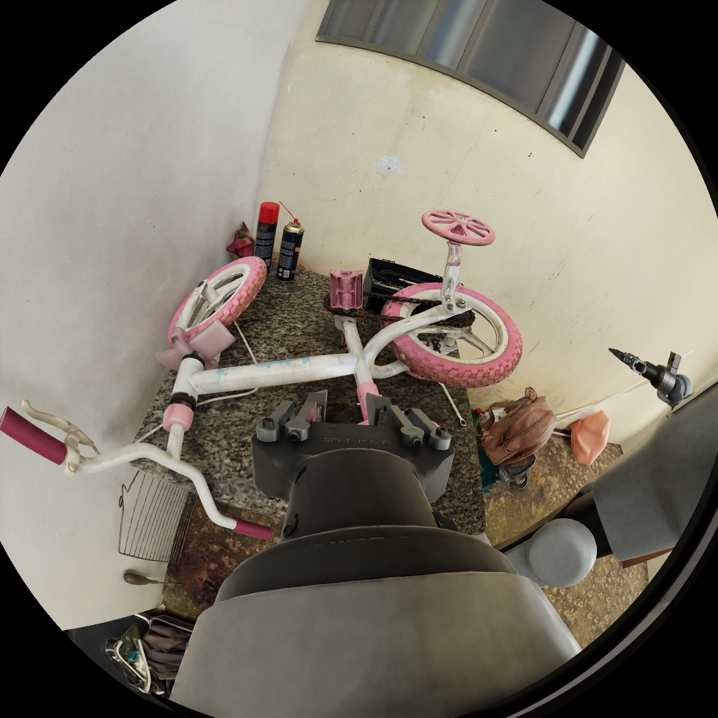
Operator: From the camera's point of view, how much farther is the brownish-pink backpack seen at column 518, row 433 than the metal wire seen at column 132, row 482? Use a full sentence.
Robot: In this image, the brownish-pink backpack seen at column 518, row 433 is behind the metal wire seen at column 132, row 482 by roughly 45.8 centimeters.
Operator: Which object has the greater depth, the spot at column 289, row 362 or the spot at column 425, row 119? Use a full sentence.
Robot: Between the spot at column 289, row 362 and the spot at column 425, row 119, the one lying at greater depth is the spot at column 425, row 119.
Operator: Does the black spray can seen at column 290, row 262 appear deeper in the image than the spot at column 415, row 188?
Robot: No
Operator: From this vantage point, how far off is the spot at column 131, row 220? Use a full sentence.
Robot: The distance between the lens and the spot at column 131, row 220 is 31.4 centimeters.
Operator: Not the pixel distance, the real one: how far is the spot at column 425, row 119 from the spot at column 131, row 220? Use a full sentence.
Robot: The spot at column 131, row 220 lies at a distance from the spot at column 425, row 119 of about 82.9 centimeters.
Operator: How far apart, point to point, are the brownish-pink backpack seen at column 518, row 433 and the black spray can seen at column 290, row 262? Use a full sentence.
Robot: As the crow flies, the brownish-pink backpack seen at column 518, row 433 to the black spray can seen at column 290, row 262 is 97.2 centimeters.
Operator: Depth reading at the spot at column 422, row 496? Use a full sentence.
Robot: The spot at column 422, row 496 appears at a camera distance of 7.4 centimeters.
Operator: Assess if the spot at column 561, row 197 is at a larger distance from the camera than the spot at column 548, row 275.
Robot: No
